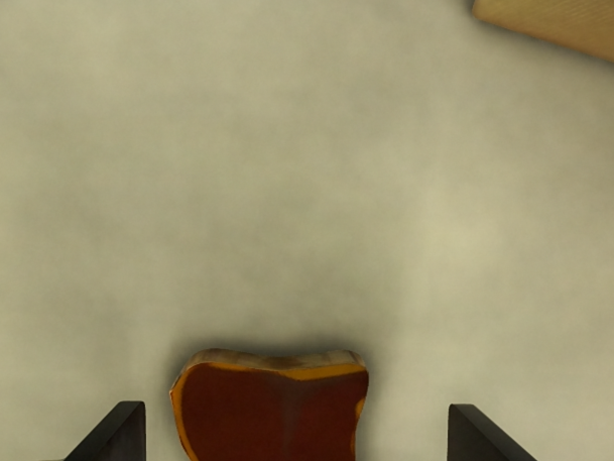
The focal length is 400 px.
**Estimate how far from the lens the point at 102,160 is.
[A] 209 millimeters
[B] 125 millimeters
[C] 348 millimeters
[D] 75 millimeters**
B

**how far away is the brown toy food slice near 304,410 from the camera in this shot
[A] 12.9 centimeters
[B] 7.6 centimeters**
A

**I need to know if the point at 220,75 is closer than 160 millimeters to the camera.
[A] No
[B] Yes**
B

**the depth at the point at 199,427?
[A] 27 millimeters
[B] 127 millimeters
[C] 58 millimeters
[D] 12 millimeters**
B

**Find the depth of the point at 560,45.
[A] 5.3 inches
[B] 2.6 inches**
A

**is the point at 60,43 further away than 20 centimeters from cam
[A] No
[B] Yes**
A

